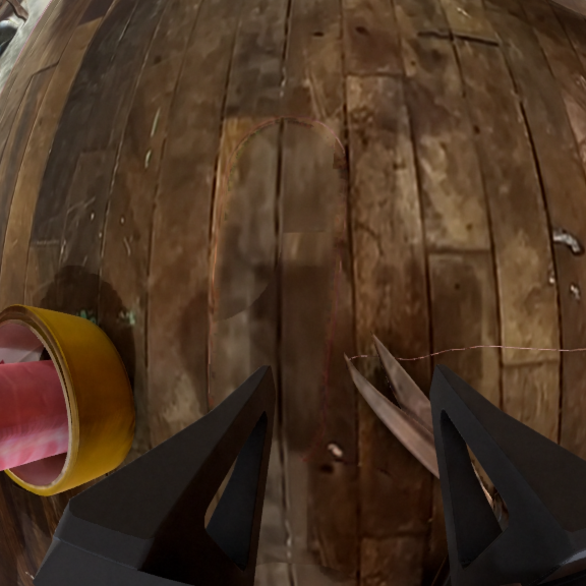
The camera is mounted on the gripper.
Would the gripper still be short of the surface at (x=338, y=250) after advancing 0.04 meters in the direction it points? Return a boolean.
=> True
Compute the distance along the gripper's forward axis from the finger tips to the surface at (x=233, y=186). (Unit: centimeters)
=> 9.2 centimeters
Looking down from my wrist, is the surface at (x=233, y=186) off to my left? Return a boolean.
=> True
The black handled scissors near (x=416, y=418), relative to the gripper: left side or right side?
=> Right
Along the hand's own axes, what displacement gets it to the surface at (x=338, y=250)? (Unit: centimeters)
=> Left 0.6 centimeters, up 1.4 centimeters, forward 7.0 centimeters
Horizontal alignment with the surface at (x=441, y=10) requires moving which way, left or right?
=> Right
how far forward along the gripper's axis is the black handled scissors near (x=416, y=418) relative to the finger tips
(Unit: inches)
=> 0.7 inches
